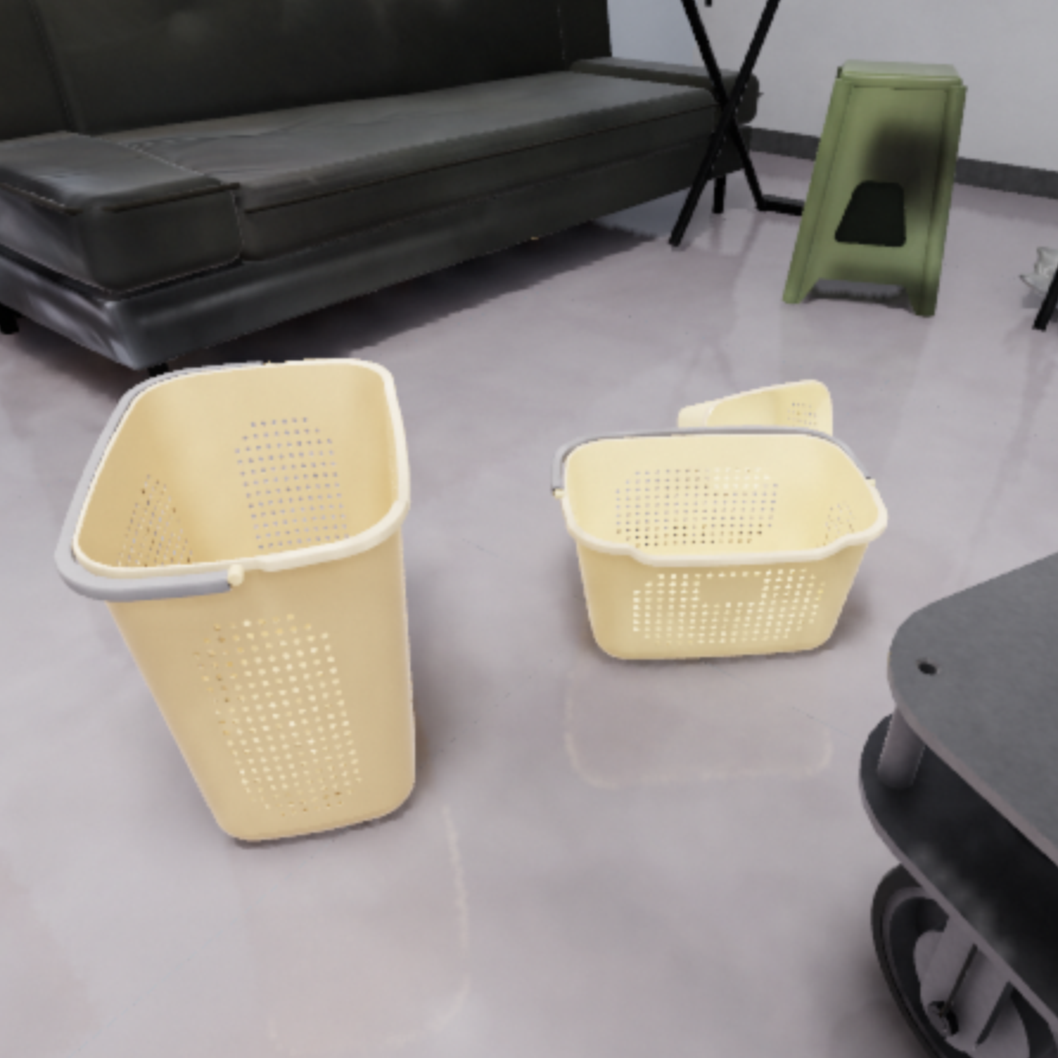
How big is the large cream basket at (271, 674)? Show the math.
True span ≈ 42.6 cm
Edges: (229, 365), (238, 837)
Span in pixels = √((238 − 229)² + (837 − 365)²) = 472 px
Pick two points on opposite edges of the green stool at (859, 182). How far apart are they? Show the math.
True span ≈ 27.8 cm
Edges: (811, 175), (950, 195)
Span in pixels = √((950 − 811)² + (195 − 175)²) = 140 px
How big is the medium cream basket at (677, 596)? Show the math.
True span ≈ 30.4 cm
Edges: (576, 547), (880, 533)
Span in pixels = √((880 − 576)² + (547 − 533)²) = 304 px
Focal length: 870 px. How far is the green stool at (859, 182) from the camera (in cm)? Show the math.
Depth = focal length × true span ÷ span in pixels = 870 × 27.8 ÷ 140 = 172.8 cm
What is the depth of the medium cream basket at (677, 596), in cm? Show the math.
Depth = focal length × true span ÷ span in pixels = 870 × 30.4 ÷ 304 = 87.0 cm
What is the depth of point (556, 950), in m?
0.694
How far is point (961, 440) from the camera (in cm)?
141.5
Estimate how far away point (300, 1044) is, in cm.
63.2
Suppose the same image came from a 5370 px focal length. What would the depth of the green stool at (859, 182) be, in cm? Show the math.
Depth = focal length × true span ÷ span in pixels = 5370 × 27.8 ÷ 140 = 1066.3 cm
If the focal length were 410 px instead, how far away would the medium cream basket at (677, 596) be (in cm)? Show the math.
Depth = focal length × true span ÷ span in pixels = 410 × 30.4 ÷ 304 = 41.0 cm
